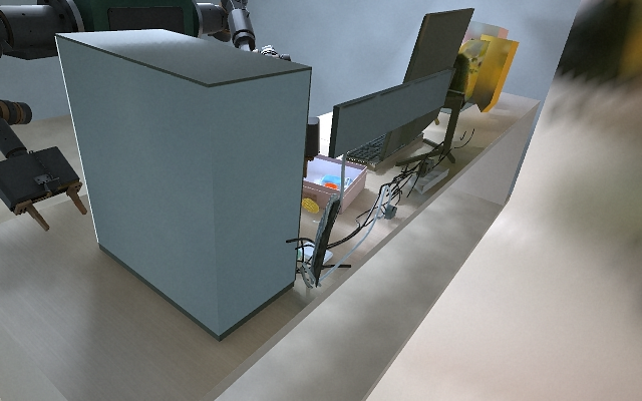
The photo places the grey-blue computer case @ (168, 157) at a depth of 60.0 cm.
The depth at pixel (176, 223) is 65.1 cm.
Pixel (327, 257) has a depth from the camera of 92.9 cm.
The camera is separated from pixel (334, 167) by 129.3 cm.
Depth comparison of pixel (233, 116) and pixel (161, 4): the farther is pixel (161, 4).
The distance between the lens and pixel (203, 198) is 58.1 cm.
